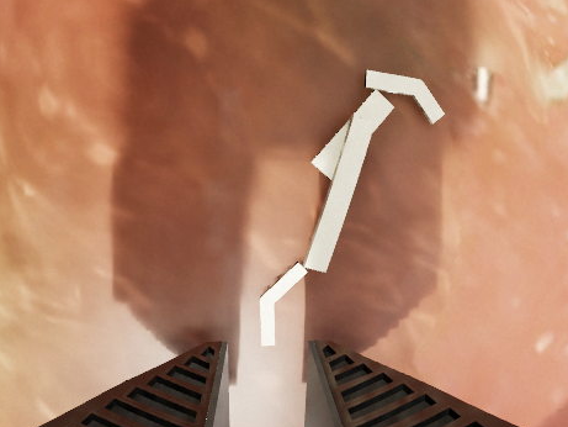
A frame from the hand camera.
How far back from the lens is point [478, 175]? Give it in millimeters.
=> 102 millimeters
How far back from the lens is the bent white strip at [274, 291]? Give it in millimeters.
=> 97 millimeters
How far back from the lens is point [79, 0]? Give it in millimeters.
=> 88 millimeters
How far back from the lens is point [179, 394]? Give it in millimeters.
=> 64 millimeters
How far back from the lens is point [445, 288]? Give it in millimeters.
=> 103 millimeters
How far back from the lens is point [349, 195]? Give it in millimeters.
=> 95 millimeters
